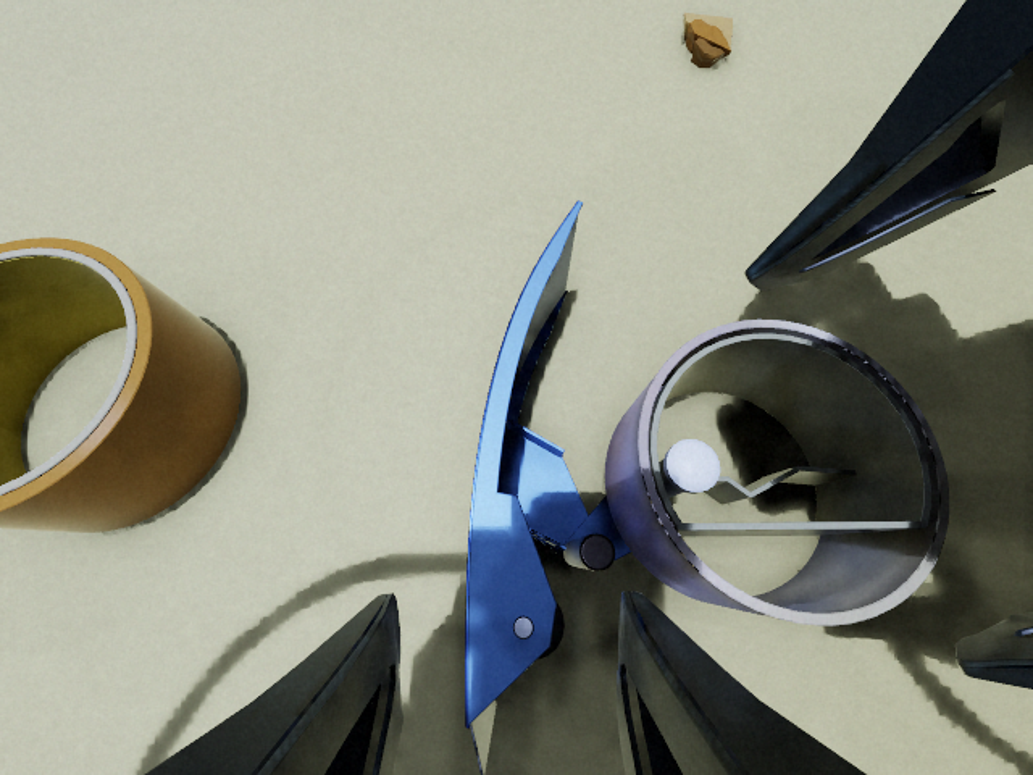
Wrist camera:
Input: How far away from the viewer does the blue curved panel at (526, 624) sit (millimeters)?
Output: 107 mm.
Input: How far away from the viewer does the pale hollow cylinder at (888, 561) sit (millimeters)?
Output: 127 mm.
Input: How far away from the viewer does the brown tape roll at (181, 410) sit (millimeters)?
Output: 153 mm.
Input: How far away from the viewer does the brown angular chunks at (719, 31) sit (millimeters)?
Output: 240 mm.
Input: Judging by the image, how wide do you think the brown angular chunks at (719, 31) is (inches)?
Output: 0.9 in.
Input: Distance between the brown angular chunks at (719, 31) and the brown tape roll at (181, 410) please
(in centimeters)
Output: 29.9 cm.
